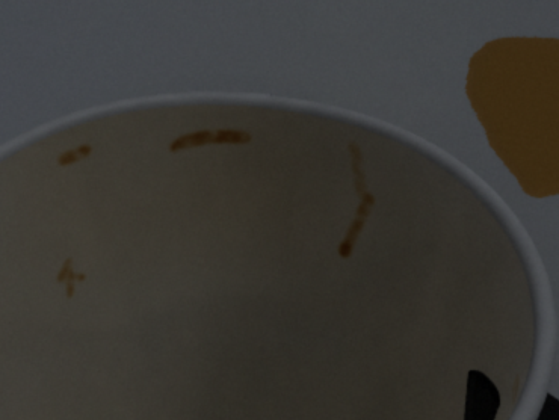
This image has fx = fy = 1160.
Q1. What's the camera depth reading for the spot at pixel (x=512, y=6)? Measure in centimetres. Return JSON.
A1. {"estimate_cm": 39.4}

Q2. Is it more than 8.7cm from the camera to the white paper cup at (x=89, y=318)? Return JSON.
A2. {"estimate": true}

Q3. Say how far the white paper cup at (x=89, y=318) is from the spot at pixel (x=411, y=376). Measure in centimetres. Return JSON.
A3. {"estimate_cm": 5.3}

Q4. Which is further off, the spot at pixel (x=215, y=228) or the spot at pixel (x=407, y=2)? Return JSON.
A4. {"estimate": "spot at pixel (x=407, y=2)"}

Q5. The spot at pixel (x=91, y=77) from the spot at pixel (x=407, y=2), distance? Measure in centimetres. Return JSON.
A5. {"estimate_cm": 11.1}

